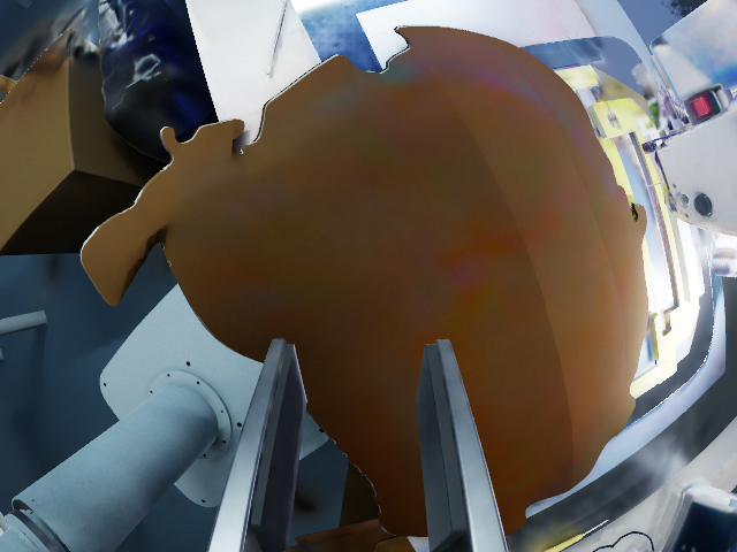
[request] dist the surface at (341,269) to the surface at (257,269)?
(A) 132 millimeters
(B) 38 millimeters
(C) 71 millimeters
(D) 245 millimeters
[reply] C
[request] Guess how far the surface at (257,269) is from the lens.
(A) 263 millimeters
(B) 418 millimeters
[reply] A
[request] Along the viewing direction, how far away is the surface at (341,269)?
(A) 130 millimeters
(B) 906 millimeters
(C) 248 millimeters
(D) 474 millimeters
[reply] C
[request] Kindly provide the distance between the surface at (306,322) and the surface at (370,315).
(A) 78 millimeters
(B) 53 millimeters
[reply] B
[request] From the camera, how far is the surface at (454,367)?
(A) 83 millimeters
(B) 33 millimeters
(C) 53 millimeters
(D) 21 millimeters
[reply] A
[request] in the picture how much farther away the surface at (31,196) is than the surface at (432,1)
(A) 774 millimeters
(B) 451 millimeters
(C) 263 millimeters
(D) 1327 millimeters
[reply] C
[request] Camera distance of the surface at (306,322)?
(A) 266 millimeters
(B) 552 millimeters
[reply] A
